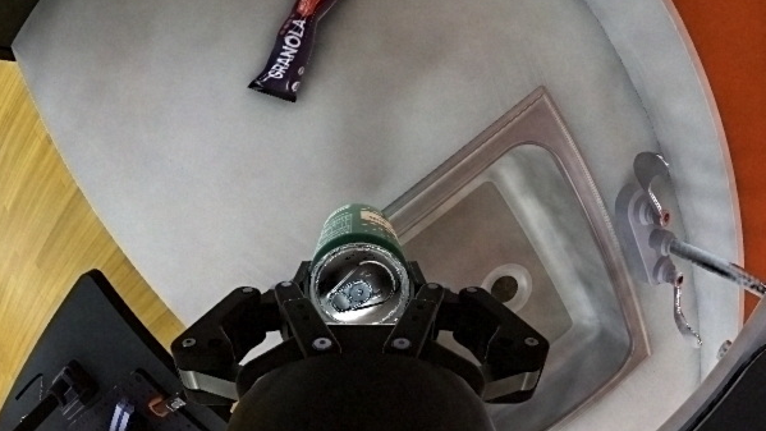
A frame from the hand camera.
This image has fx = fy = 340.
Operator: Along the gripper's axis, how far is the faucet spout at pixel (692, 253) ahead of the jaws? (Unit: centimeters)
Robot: approx. 2.8 cm
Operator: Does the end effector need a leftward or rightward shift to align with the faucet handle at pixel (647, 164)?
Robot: right
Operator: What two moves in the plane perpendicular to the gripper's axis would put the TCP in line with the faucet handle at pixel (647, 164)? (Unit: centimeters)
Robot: right by 26.4 cm, then up by 7.3 cm
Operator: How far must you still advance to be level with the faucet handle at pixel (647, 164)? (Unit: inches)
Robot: approx. 1.6 in
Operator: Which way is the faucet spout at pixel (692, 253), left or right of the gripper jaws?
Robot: right
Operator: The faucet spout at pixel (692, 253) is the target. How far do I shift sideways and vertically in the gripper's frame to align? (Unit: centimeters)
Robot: right by 35.9 cm, then down by 1.6 cm
